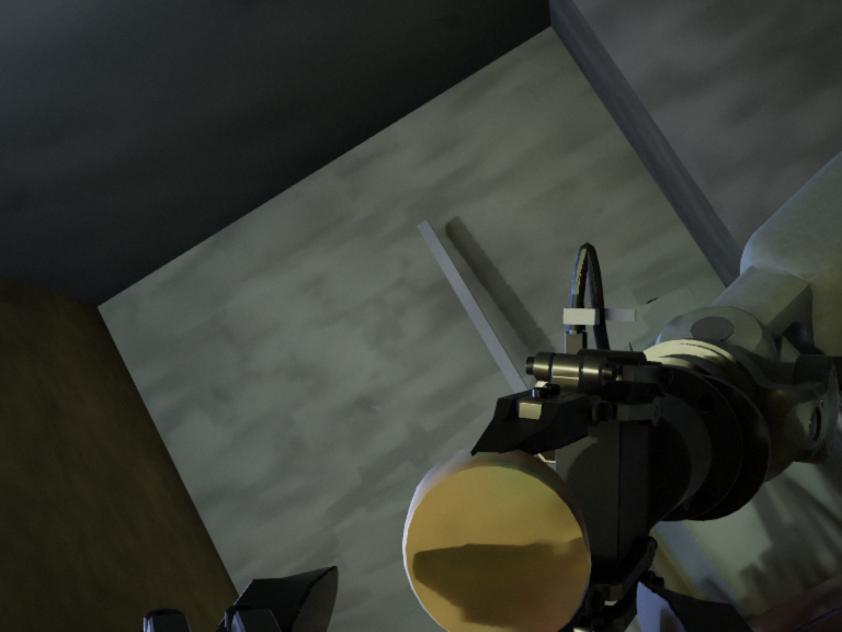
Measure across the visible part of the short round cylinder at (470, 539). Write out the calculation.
True size ~ 4.9 cm
Opposite edges: (403, 539), (588, 539)
Apparent size = 588 - 403 = 185 px
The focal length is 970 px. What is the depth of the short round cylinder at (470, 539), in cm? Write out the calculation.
Depth = focal length * true size / apparent size = 970 * 4.9 / 185 = 25.7 cm
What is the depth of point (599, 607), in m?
0.311
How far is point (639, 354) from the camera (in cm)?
35.2
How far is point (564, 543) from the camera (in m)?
0.254
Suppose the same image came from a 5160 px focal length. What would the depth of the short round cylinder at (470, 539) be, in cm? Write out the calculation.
Depth = focal length * true size / apparent size = 5160 * 4.9 / 185 = 136.7 cm
